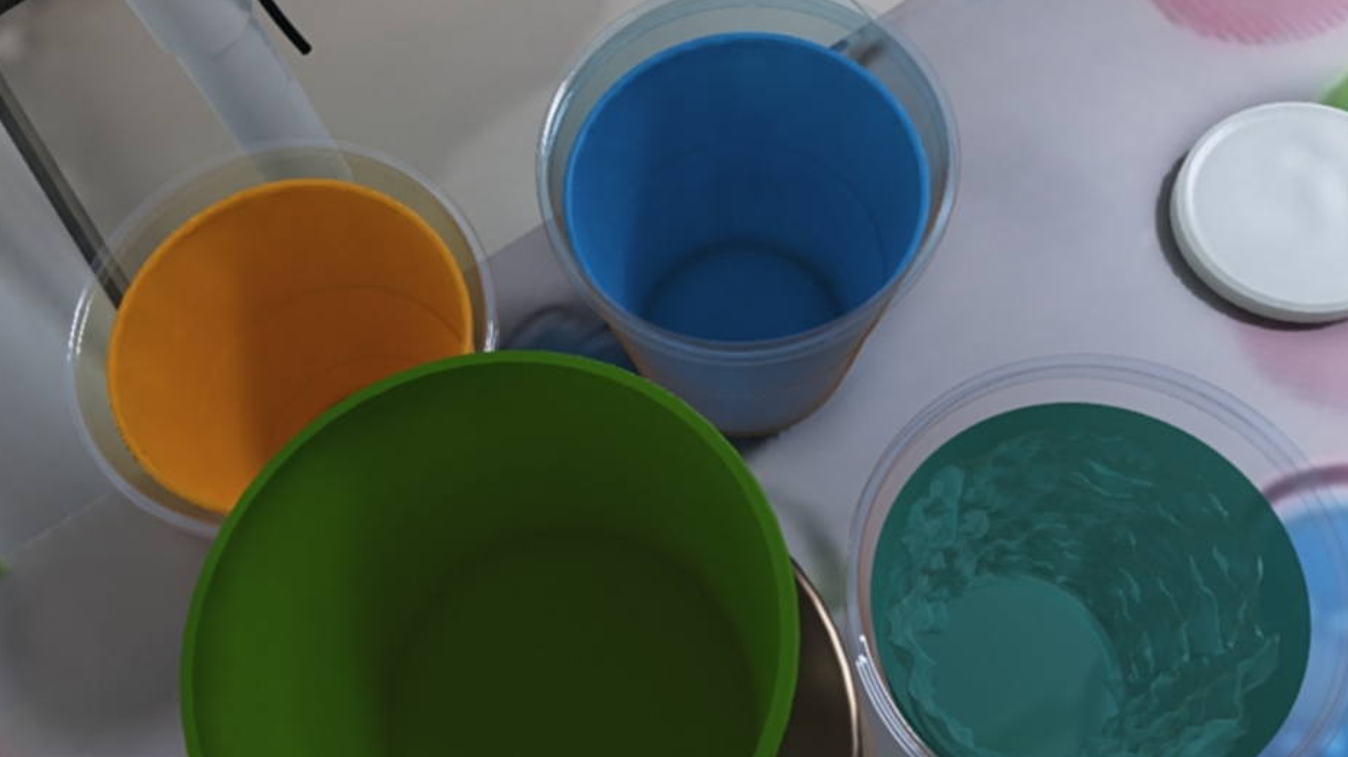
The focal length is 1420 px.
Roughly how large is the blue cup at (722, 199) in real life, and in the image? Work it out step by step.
Physical size ≈ 8.0 cm
Endpoints: (619, 339), (868, 5)
Size in pixels = √((868 − 619)² + (339 − 5)²) = 417 px
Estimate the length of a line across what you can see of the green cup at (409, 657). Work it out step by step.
Physical size ≈ 5.6 cm
Endpoints: (180, 657), (799, 657)
Size in pixels = 799 − 180 = 619 px
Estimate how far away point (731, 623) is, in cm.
16.7
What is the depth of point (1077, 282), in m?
0.33
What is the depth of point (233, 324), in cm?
30.1
